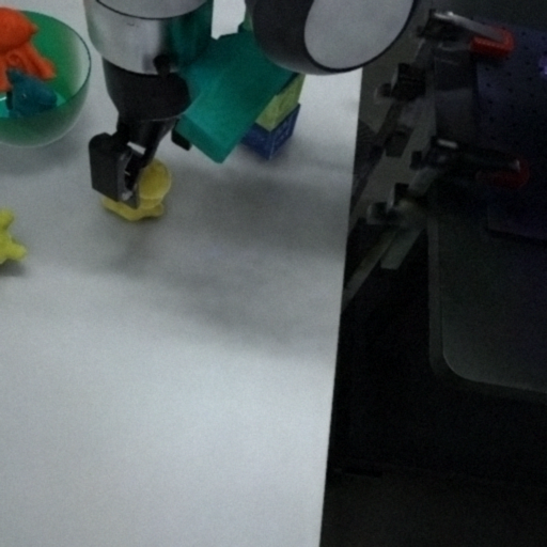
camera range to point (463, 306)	488 mm
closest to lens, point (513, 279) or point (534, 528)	Point (513, 279)
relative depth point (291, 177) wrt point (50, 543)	208 mm
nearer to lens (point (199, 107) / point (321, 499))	Point (199, 107)
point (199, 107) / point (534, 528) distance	1140 mm
